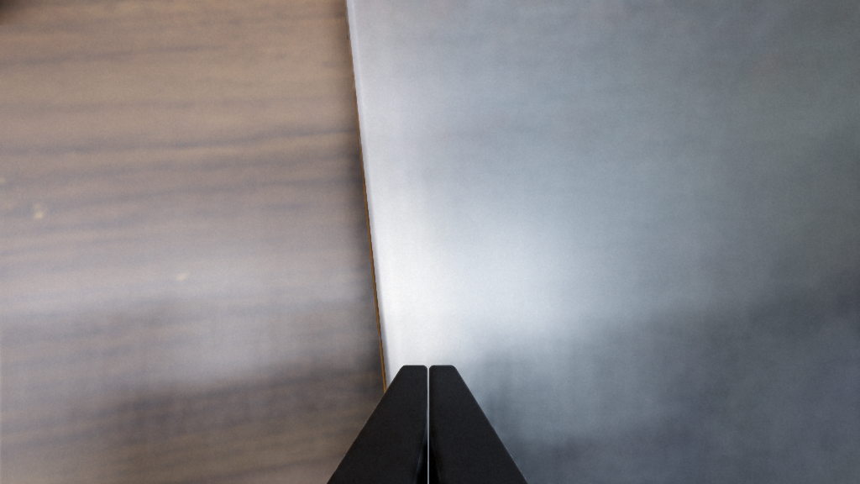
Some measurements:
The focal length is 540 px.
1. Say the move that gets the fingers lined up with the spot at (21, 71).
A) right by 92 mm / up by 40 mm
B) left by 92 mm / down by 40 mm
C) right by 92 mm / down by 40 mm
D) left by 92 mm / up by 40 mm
D)
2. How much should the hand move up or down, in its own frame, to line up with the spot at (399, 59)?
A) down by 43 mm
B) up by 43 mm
B)
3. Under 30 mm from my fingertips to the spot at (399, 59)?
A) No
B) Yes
A)
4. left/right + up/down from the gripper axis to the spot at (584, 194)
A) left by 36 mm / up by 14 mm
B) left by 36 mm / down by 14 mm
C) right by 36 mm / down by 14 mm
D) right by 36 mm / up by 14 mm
D)
